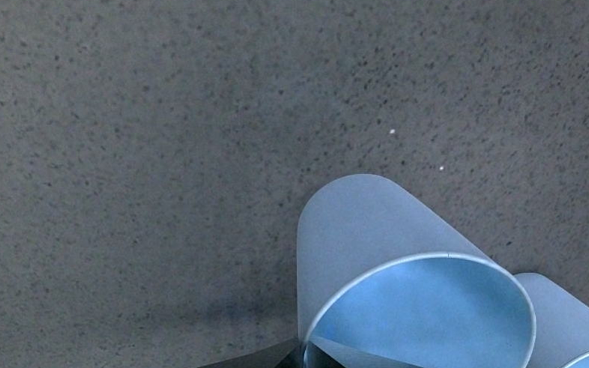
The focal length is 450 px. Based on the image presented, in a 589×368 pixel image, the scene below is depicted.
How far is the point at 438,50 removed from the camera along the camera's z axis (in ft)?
0.843

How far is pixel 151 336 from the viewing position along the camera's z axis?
0.317 meters

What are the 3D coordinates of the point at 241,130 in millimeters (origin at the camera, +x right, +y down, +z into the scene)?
(-31, -32, 262)

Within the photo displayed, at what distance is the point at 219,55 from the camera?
0.797ft

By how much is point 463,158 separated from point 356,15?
0.379 feet

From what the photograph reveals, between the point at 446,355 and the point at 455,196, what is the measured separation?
0.140 m

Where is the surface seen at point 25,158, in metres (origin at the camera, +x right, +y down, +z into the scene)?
(-0.153, -0.015, 0.253)

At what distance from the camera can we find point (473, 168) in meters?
0.293

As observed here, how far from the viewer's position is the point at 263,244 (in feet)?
0.974

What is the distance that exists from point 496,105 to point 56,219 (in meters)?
0.277

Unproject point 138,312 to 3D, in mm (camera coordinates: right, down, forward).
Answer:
(-106, 86, 307)

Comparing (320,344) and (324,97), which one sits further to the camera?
(324,97)

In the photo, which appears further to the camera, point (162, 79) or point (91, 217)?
point (91, 217)

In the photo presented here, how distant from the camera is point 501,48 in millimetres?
261

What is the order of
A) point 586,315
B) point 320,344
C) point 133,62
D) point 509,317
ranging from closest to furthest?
point 320,344, point 509,317, point 133,62, point 586,315

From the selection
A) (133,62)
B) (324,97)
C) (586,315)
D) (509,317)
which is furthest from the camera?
(586,315)

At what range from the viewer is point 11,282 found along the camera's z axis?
28.5 cm

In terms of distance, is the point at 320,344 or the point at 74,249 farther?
the point at 74,249

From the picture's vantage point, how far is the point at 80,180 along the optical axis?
10.34 inches

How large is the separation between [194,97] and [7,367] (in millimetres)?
233

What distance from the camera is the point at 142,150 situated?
26.0 centimetres

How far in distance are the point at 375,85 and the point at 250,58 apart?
0.074 meters

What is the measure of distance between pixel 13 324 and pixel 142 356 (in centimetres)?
8.6
